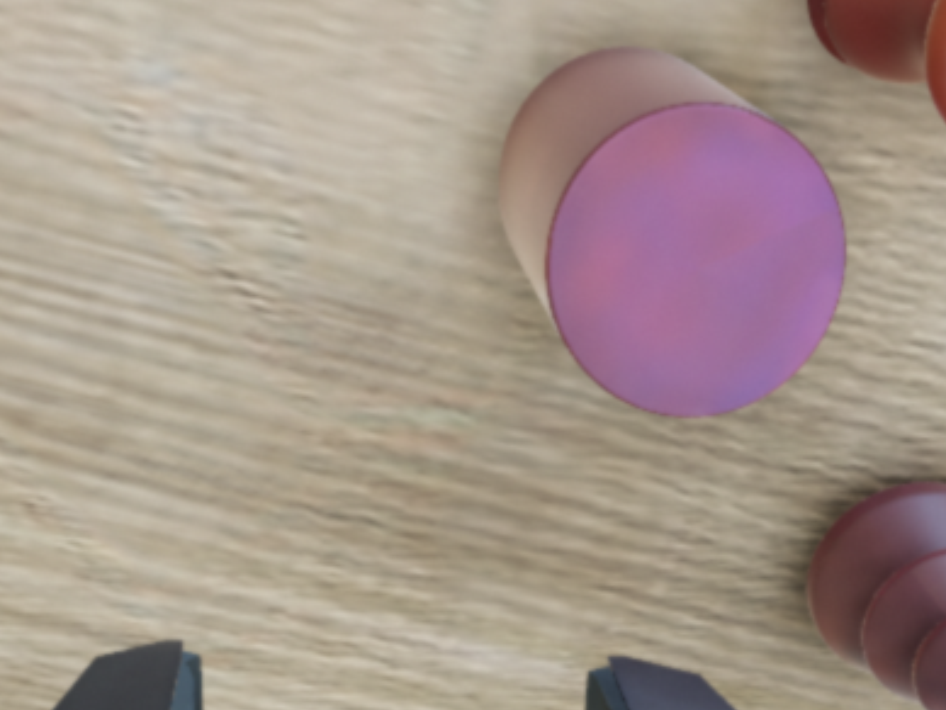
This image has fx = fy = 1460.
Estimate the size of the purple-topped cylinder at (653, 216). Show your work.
Actual size ~ 5.3 cm
Edges: (530, 93), (802, 365)
Size in pixels = sqrt((802 - 530)**2 + (365 - 93)**2) = 385 px
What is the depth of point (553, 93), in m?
0.200
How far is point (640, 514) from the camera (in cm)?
23.9
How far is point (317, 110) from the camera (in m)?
0.209
